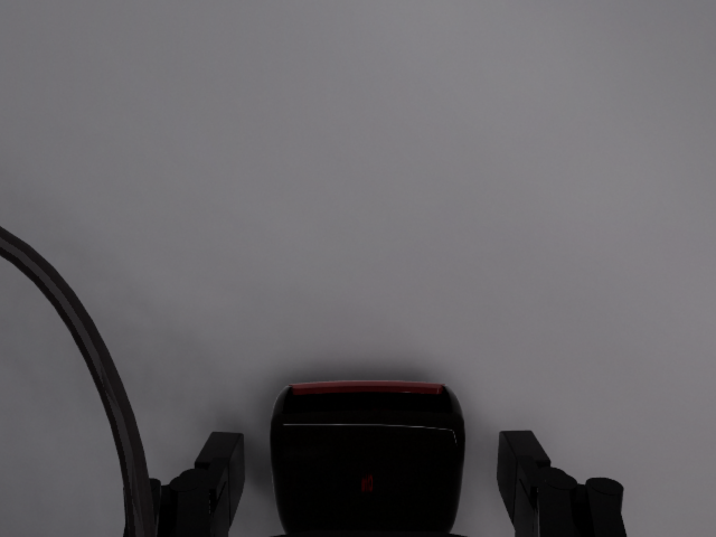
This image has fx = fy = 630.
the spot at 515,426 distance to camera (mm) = 199
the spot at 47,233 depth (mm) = 188
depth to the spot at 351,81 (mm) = 180
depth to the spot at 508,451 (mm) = 161
